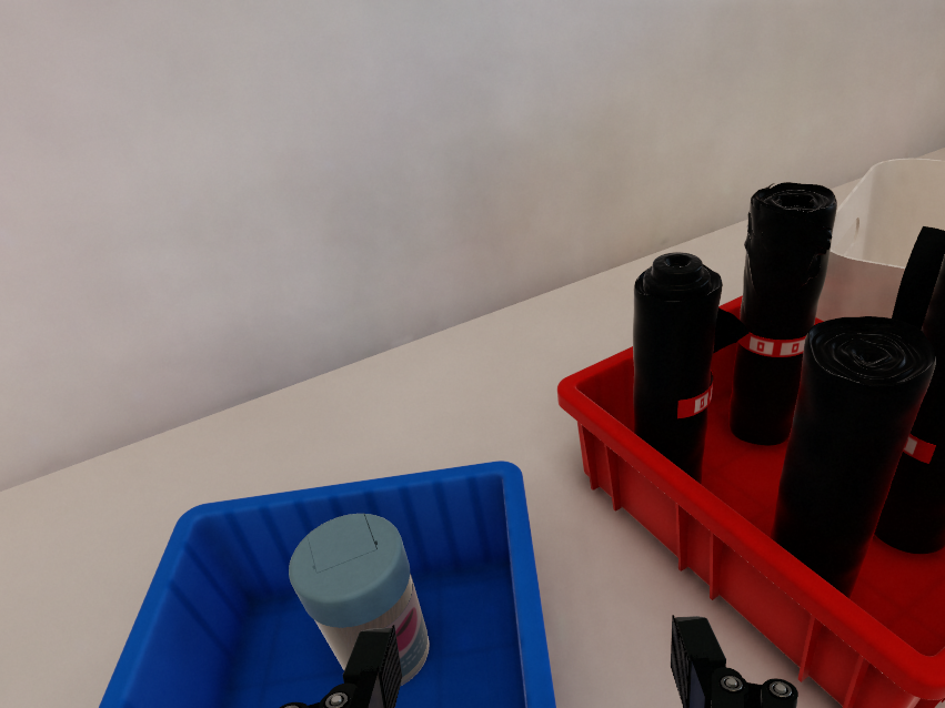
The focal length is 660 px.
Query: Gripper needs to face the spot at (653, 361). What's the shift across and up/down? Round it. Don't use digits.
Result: right: six centimetres and up: three centimetres
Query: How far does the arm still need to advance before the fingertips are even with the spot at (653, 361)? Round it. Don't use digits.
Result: seventeen centimetres
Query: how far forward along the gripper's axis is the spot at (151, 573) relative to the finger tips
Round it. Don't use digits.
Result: twenty-one centimetres
